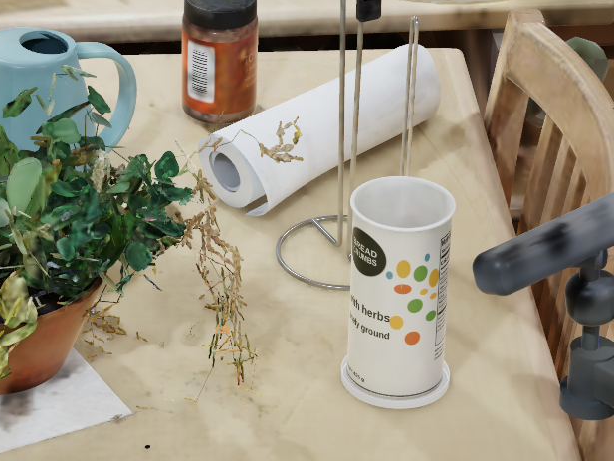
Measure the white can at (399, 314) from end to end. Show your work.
Real size: about 19.2 cm
Opposite edges: (398, 400), (403, 176)
Apparent size = sqrt((403 - 398)^2 + (400 - 176)^2) = 224 px
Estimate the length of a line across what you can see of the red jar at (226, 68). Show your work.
Real size: about 7.5 cm
Opposite edges: (182, 68), (257, 69)
Apparent size = sqrt((257 - 182)^2 + (69 - 68)^2) = 75 px
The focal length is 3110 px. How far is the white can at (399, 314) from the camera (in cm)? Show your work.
Distance from the camera = focal length * real size / apparent size = 3110 * 19.2 / 224 = 266.6 cm
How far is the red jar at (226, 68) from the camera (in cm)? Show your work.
Distance from the camera = focal length * real size / apparent size = 3110 * 7.5 / 75 = 311.0 cm
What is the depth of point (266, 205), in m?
2.957
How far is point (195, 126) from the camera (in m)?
3.092
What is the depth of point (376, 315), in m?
2.633
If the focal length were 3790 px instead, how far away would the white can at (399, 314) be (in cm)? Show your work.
Distance from the camera = focal length * real size / apparent size = 3790 * 19.2 / 224 = 324.9 cm
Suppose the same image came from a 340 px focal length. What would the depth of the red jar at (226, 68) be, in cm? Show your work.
Distance from the camera = focal length * real size / apparent size = 340 * 7.5 / 75 = 34.0 cm
